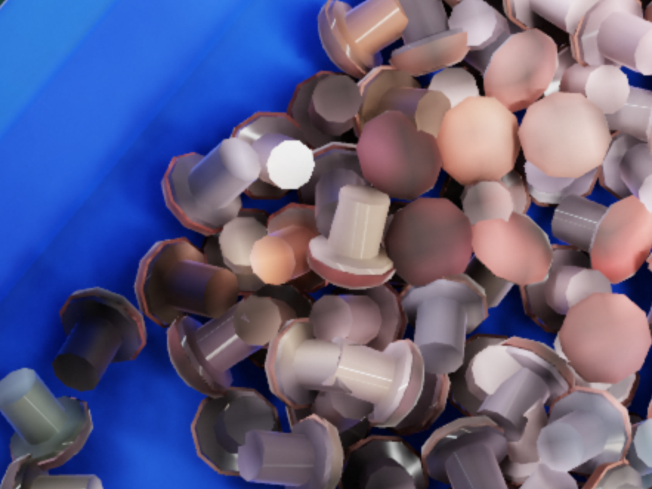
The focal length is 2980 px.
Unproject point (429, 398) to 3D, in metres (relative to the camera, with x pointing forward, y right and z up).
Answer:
(0.394, 0.014, -0.020)

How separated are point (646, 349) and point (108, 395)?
0.073 meters

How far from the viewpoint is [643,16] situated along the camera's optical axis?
41.3 cm

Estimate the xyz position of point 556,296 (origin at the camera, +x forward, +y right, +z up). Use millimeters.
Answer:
(395, 31, -7)

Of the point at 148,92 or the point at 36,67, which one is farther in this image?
the point at 148,92

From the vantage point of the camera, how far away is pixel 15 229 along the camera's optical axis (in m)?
0.396

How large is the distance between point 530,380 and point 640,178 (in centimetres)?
3.1

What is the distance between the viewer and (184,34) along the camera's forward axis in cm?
40.3

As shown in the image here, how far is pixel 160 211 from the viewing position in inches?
16.05

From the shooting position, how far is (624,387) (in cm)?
39.5

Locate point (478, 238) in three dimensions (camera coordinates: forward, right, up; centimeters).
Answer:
(39.4, 2.0, 0.1)

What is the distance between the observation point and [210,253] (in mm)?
403

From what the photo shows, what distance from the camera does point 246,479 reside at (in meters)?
0.388

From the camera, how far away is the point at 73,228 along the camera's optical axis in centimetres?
40.7

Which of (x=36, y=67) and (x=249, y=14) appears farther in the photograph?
(x=249, y=14)

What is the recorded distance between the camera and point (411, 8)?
1.313 ft

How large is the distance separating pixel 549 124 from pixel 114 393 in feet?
0.226

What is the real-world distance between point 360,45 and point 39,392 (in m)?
0.064

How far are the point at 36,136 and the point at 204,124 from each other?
32 mm
